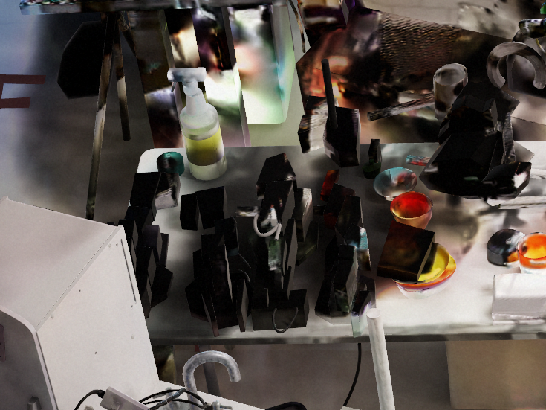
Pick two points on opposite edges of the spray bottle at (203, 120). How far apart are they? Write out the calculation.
True span ≈ 8.4 cm
Edges: (181, 126), (218, 117)
Span in pixels = √((218 - 181)² + (126 - 117)²) = 38 px
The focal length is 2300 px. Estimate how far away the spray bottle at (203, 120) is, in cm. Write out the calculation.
Depth = focal length × true span / span in pixels = 2300 × 8.4 / 38 = 508.4 cm
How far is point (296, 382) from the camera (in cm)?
552.9
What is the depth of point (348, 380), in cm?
551.6
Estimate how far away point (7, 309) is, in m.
3.883
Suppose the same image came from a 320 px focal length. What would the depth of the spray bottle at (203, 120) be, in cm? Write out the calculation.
Depth = focal length × true span / span in pixels = 320 × 8.4 / 38 = 70.7 cm
